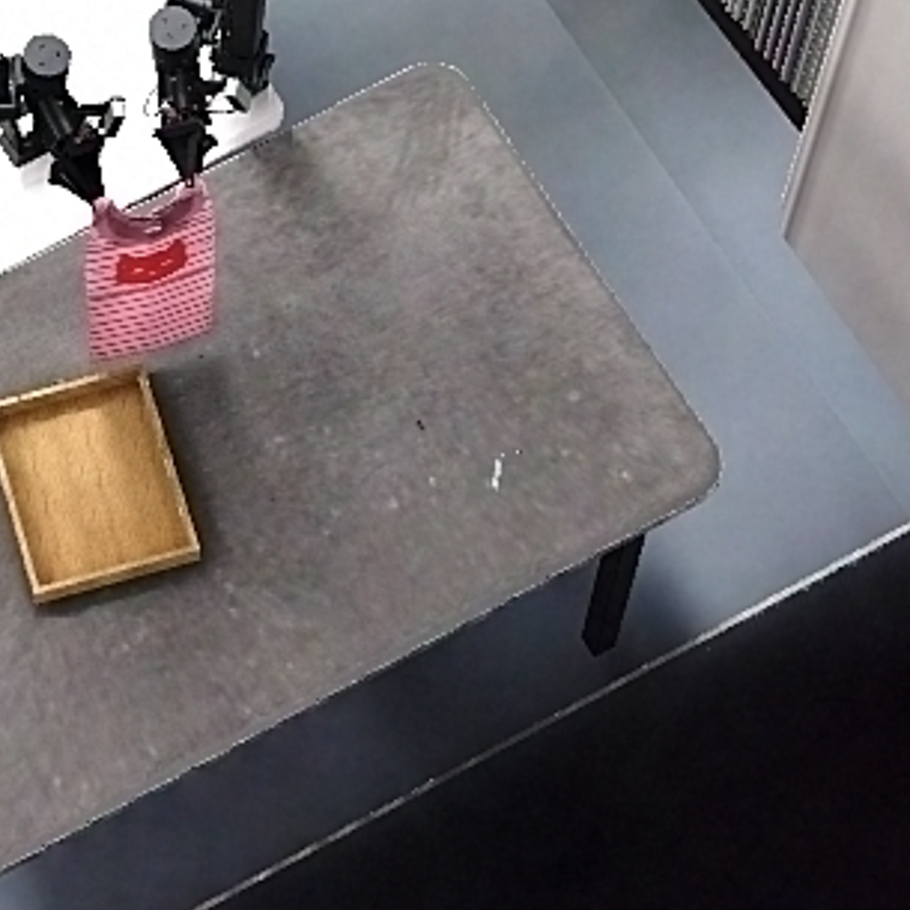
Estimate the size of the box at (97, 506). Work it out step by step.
Physical size ≈ 30.3 cm
Edge pixels: (61, 379), (119, 581)
Size in pixels = √((119 - 61)² + (581 - 379)²) = 210 px
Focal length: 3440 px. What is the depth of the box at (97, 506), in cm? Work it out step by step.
Depth = focal length · physical size / size in pixels = 3440 · 30.3 / 210 = 496.3 cm
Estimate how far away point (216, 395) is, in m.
4.772
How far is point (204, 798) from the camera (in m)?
5.308
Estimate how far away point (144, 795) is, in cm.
454.2
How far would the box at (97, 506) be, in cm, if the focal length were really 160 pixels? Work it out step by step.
Depth = focal length · physical size / size in pixels = 160 · 30.3 / 210 = 23.1 cm
